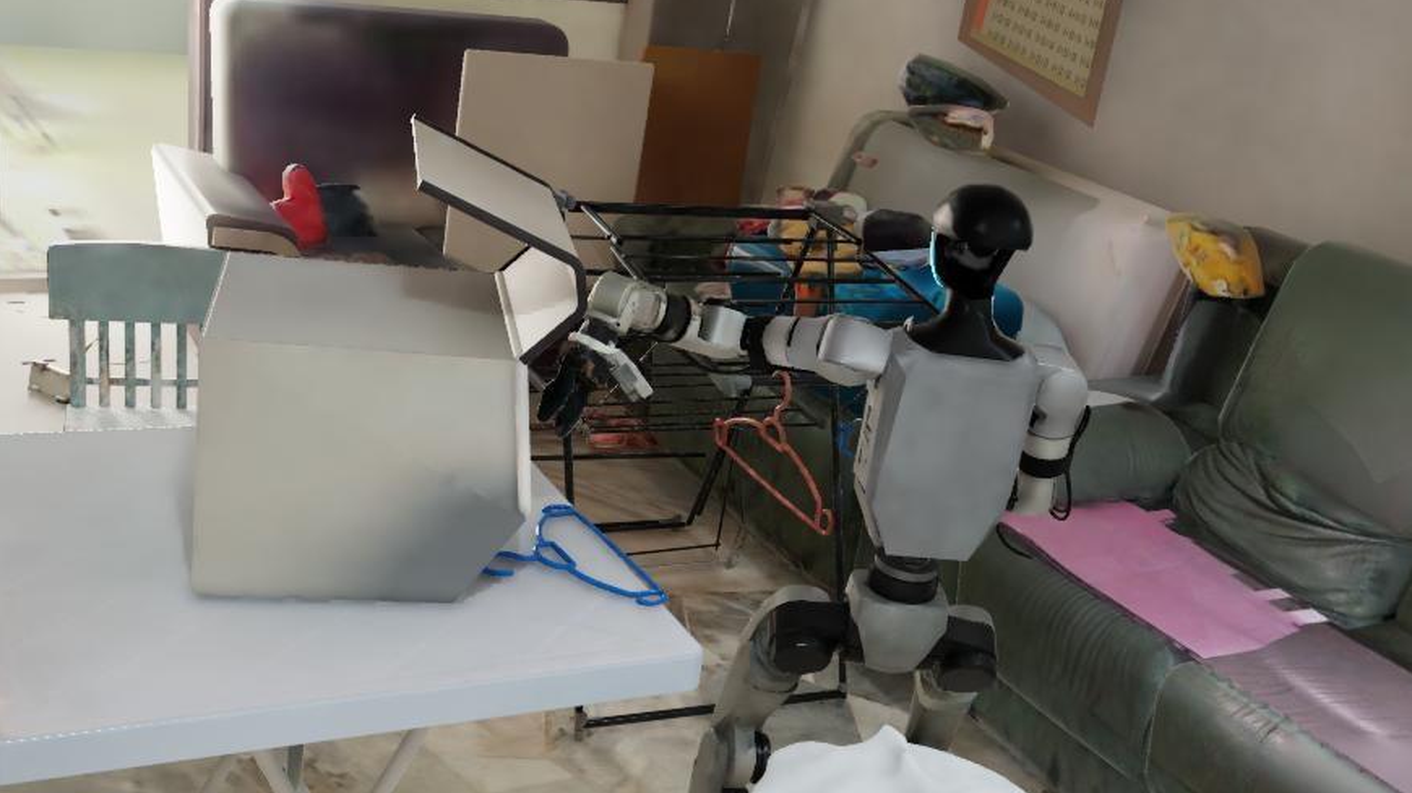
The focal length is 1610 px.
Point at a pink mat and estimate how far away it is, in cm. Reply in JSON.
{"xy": [1182, 605], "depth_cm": 291.2}
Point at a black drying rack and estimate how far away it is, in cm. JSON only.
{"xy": [833, 224], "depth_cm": 312.1}
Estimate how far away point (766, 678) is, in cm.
228.7
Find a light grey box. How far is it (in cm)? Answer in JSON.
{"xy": [301, 355], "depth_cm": 172.3}
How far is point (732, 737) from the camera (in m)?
2.400
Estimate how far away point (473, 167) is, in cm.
188.9
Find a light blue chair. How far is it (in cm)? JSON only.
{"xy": [166, 271], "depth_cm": 334.9}
